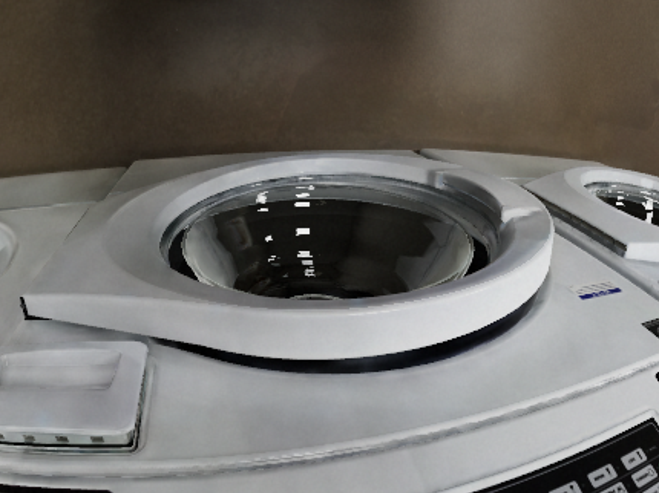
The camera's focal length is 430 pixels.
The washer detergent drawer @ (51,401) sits twenty-three centimetres from the camera.
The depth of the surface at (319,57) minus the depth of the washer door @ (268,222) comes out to thirty-two centimetres.
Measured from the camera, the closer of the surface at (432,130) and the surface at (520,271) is the surface at (520,271).
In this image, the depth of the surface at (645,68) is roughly one hundred eighteen centimetres.
